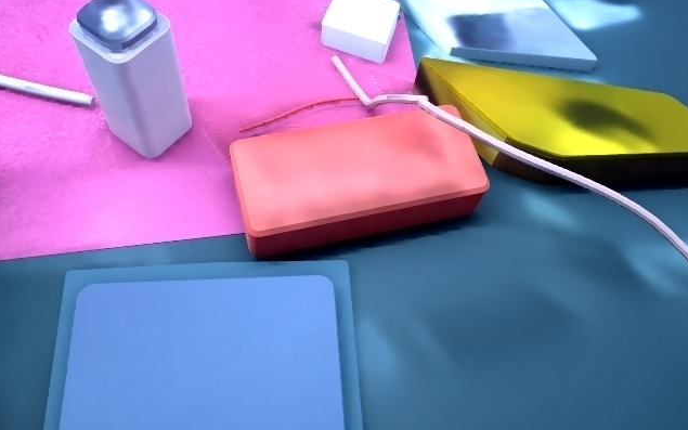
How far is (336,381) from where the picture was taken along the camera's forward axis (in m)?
0.390

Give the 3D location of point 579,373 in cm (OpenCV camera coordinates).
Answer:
(16.0, 10.8, 42.0)

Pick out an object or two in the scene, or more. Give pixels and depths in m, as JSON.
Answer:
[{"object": "white rectangular container", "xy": [146, 108], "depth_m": 0.422}, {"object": "white cable", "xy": [462, 126], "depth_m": 0.419}, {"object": "white power adapter", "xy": [363, 31], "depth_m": 0.516}, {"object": "red case", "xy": [359, 181], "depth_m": 0.431}]

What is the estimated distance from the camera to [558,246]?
1.526 feet

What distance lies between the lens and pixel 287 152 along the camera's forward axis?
0.437 m

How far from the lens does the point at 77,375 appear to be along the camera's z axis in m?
0.378

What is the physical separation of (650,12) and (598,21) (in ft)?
0.190

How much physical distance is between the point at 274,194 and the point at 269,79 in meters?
0.140

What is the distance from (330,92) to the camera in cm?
51.5

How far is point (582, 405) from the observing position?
40.9cm

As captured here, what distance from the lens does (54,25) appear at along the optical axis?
0.525 meters

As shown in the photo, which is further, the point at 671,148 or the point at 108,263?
the point at 671,148

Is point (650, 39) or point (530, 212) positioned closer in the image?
point (530, 212)

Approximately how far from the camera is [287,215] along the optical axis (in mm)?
413

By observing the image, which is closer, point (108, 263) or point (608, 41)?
point (108, 263)

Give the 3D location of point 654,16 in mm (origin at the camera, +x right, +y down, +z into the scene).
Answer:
(300, -192, 594)

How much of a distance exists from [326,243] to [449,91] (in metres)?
0.155

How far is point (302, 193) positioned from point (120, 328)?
0.147m
